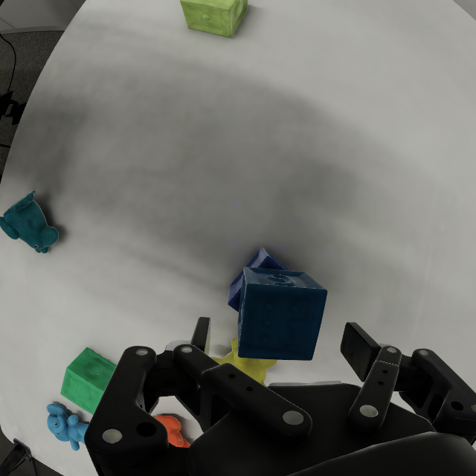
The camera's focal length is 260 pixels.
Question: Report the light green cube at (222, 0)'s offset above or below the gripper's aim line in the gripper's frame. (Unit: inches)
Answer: up: 11.4

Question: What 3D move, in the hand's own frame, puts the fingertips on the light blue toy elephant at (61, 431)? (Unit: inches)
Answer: left: 11.4; down: 9.6; forward: 3.0

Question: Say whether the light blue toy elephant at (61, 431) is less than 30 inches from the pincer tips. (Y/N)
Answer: Y

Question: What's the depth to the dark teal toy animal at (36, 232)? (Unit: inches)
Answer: 9.5

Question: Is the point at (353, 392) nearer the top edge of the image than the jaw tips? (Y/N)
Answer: N

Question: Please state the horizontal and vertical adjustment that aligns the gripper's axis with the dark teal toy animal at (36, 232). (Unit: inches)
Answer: left: 9.6; up: 2.3

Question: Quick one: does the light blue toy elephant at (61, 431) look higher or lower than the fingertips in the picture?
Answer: lower

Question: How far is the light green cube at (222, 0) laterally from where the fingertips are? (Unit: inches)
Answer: left: 1.5

